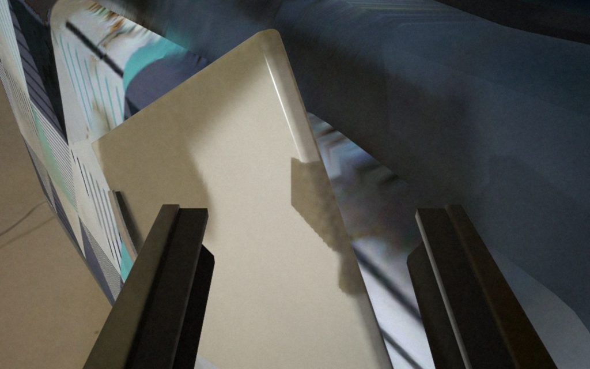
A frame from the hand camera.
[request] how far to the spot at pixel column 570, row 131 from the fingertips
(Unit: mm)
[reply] 96 mm.
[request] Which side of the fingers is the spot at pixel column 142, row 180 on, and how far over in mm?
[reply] Left: 112 mm.
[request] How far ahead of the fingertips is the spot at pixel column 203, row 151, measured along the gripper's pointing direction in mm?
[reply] 92 mm.
